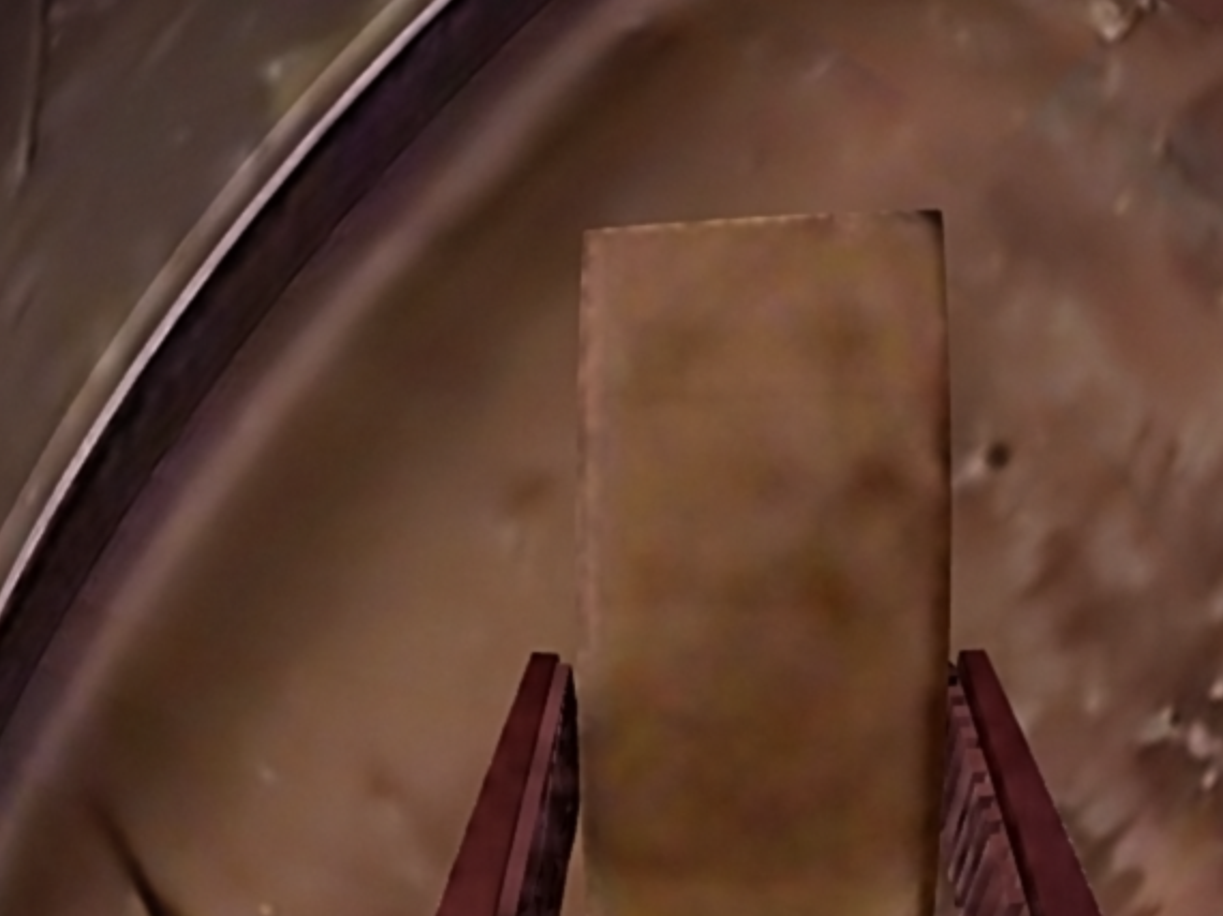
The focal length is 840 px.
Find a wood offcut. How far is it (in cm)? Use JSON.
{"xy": [792, 597], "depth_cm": 10.8}
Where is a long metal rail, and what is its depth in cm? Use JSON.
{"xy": [314, 198], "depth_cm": 16.6}
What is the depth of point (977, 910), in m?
0.087
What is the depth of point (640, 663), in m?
0.106
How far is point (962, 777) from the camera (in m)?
0.097
